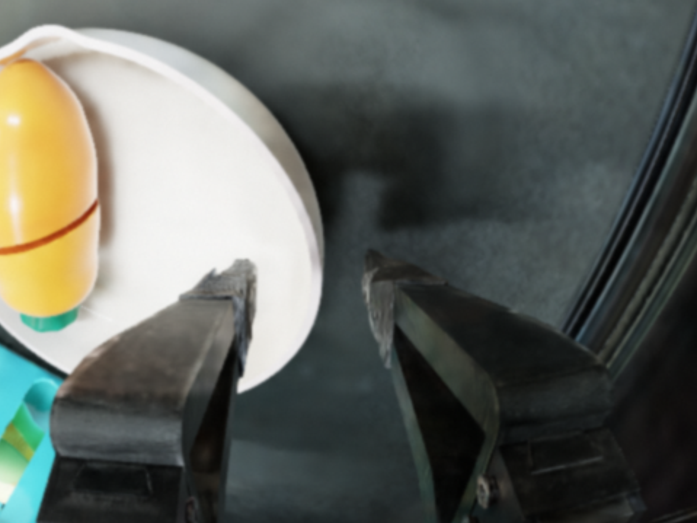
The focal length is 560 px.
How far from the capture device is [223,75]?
0.116m

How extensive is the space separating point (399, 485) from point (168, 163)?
0.593 feet

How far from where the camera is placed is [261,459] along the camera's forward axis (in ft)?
0.792

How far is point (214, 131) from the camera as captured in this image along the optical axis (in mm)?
142

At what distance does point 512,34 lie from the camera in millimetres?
128

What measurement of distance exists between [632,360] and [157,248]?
165 mm

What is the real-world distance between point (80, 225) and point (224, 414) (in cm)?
6.4

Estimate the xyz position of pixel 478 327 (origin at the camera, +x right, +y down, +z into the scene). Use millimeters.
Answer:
(23, 11, 96)

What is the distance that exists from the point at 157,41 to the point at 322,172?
5.9 centimetres

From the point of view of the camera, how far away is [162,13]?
0.128 m

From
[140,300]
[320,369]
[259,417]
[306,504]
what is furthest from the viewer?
[306,504]

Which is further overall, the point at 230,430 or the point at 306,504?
the point at 306,504

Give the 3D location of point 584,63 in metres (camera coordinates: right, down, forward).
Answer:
(0.062, -0.049, 0.131)

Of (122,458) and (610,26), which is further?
(610,26)

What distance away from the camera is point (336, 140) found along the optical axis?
148 mm

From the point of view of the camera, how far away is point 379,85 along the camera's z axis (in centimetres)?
13.8

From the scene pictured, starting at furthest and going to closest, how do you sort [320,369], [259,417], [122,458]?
1. [259,417]
2. [320,369]
3. [122,458]

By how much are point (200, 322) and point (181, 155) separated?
0.064m

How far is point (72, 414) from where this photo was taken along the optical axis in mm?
69

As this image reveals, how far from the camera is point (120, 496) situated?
2.63 inches

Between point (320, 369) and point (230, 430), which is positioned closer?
point (230, 430)

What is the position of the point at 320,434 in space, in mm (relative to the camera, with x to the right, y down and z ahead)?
(-10, 72, 226)

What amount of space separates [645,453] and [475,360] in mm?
111
